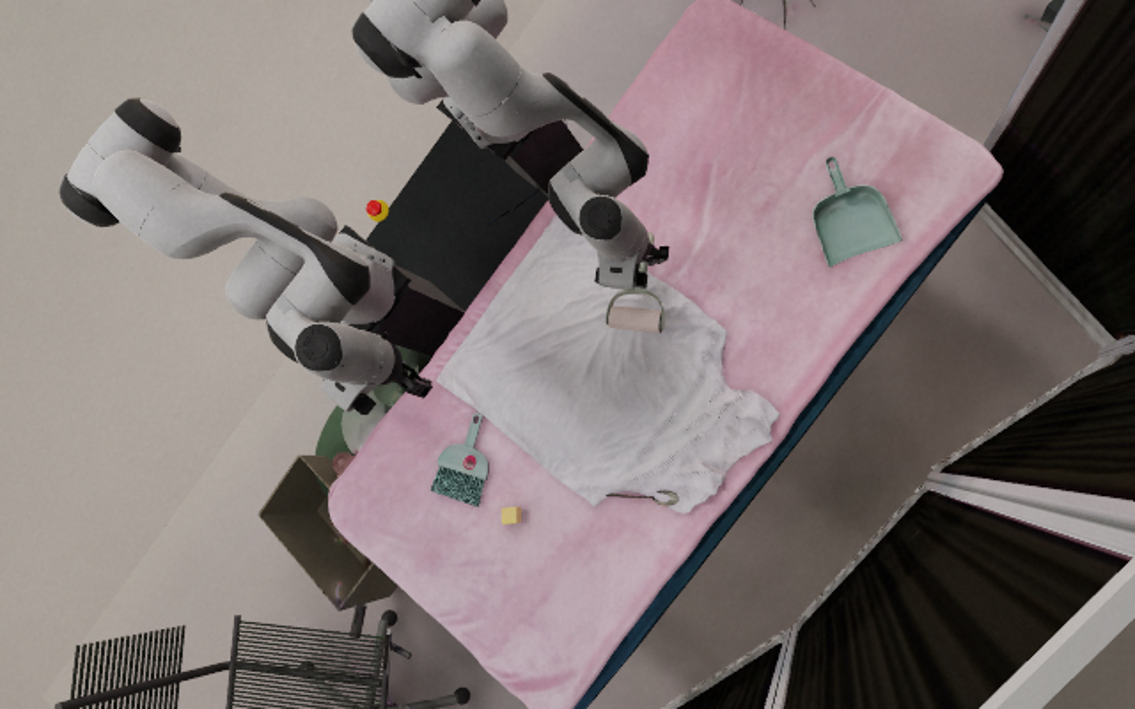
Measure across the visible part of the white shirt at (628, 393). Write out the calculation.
Real size ≈ 60.1 cm
Opposite edges: (496, 294), (728, 468)
Size in pixels = sqrt((728 - 496)^2 + (468 - 294)^2) = 290 px
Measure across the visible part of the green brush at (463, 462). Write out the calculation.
Real size ≈ 18.8 cm
Opposite edges: (453, 499), (479, 413)
Size in pixels = sqrt((479 - 453)^2 + (499 - 413)^2) = 90 px
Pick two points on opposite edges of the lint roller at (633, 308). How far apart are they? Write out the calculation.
Real size ≈ 11.2 cm
Opposite edges: (608, 306), (665, 312)
Size in pixels = sqrt((665 - 608)^2 + (312 - 306)^2) = 57 px
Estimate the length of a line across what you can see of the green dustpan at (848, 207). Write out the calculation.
Real size ≈ 19.8 cm
Opposite edges: (830, 156), (865, 252)
Size in pixels = sqrt((865 - 830)^2 + (252 - 156)^2) = 102 px
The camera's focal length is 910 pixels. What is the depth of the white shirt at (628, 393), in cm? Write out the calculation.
Distance = focal length * real size / size in pixels = 910 * 60.1 / 290 = 188.6 cm
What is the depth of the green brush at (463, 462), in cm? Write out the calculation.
Distance = focal length * real size / size in pixels = 910 * 18.8 / 90 = 190.1 cm
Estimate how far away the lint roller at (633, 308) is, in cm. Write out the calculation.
Distance = focal length * real size / size in pixels = 910 * 11.2 / 57 = 178.8 cm
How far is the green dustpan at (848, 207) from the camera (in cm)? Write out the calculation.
Distance = focal length * real size / size in pixels = 910 * 19.8 / 102 = 176.6 cm
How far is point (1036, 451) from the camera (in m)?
1.48
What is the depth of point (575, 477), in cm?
184.3
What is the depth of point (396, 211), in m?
2.66
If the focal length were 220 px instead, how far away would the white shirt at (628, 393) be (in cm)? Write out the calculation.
Distance = focal length * real size / size in pixels = 220 * 60.1 / 290 = 45.6 cm
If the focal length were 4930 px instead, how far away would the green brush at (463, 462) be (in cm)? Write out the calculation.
Distance = focal length * real size / size in pixels = 4930 * 18.8 / 90 = 1029.8 cm
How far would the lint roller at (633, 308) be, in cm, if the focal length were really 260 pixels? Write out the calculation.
Distance = focal length * real size / size in pixels = 260 * 11.2 / 57 = 51.1 cm
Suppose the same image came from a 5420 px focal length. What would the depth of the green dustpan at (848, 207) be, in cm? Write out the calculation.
Distance = focal length * real size / size in pixels = 5420 * 19.8 / 102 = 1052.1 cm
